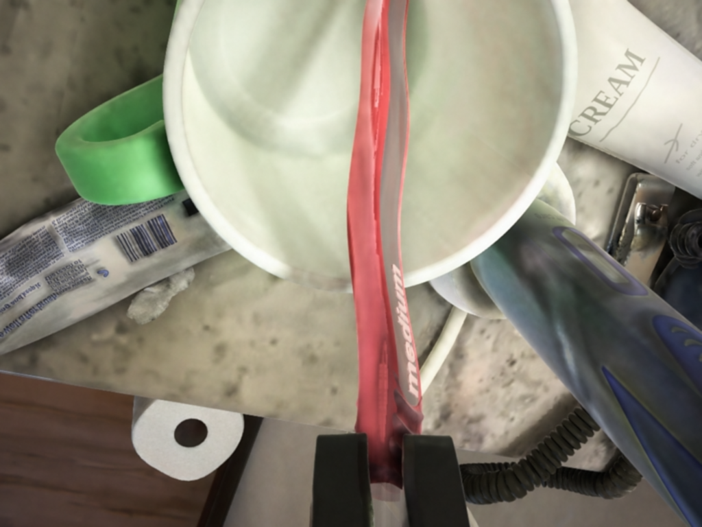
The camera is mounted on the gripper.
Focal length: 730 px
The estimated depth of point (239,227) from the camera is fourteen centimetres.
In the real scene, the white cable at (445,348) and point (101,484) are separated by one hundred nineteen centimetres, point to point.
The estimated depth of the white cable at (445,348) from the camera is twenty-six centimetres.
